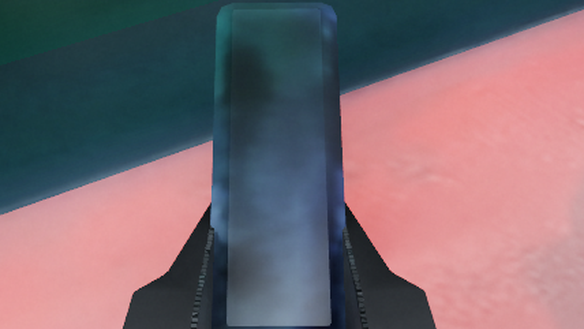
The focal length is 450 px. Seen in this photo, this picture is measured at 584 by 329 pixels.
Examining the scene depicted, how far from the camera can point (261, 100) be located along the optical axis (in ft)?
0.350

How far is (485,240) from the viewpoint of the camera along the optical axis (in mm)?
184

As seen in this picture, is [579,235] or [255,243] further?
[579,235]

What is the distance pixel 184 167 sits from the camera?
7.37 inches

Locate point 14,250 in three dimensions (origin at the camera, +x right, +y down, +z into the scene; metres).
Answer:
(-0.112, 0.035, 0.175)

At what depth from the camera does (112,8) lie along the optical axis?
21.0 centimetres

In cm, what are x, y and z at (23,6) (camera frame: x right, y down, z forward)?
(-12.7, -7.5, 20.8)

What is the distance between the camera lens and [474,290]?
179 mm

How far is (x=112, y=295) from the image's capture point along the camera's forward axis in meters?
0.172

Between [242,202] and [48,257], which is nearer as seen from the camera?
[242,202]

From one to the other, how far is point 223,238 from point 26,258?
120 millimetres

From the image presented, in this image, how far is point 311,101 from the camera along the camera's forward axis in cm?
10.7

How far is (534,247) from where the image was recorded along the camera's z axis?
0.184 metres

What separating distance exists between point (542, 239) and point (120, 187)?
0.573ft

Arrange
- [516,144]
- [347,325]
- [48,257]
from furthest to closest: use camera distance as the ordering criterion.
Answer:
1. [516,144]
2. [48,257]
3. [347,325]

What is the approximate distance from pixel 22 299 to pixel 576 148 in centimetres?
23.7

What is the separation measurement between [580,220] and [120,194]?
0.624 feet
